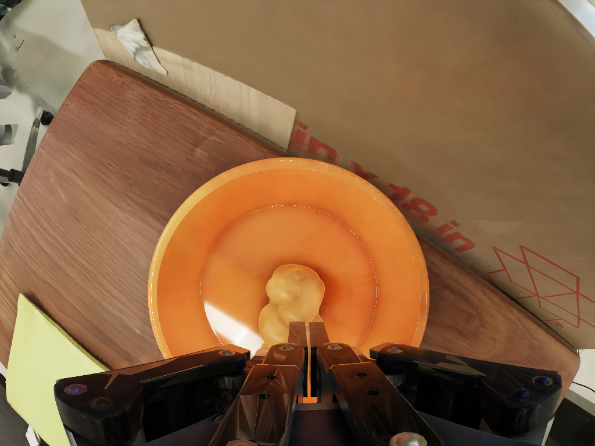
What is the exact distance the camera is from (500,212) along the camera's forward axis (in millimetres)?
149

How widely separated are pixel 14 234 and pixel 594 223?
0.439 m

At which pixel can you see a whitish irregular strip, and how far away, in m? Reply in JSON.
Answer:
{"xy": [144, 49], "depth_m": 0.185}

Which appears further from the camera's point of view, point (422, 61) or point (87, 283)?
point (87, 283)

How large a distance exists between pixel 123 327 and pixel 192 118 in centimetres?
16.8

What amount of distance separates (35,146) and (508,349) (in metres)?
1.487

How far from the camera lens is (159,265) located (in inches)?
6.11

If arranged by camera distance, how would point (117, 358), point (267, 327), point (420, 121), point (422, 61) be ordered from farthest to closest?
point (117, 358) > point (267, 327) > point (420, 121) > point (422, 61)

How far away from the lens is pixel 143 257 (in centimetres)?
19.7

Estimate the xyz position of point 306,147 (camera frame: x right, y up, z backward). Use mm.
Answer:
(7, 54, -212)

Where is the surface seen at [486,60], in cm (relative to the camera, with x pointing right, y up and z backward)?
(6.9, 6.0, -8.3)

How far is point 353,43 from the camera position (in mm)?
113

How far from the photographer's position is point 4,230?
7.76 inches

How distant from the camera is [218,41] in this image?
153 millimetres

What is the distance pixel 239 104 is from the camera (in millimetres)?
203

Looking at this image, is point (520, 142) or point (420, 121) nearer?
point (520, 142)

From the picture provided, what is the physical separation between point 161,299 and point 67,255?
11.9 cm

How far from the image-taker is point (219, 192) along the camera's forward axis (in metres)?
0.165
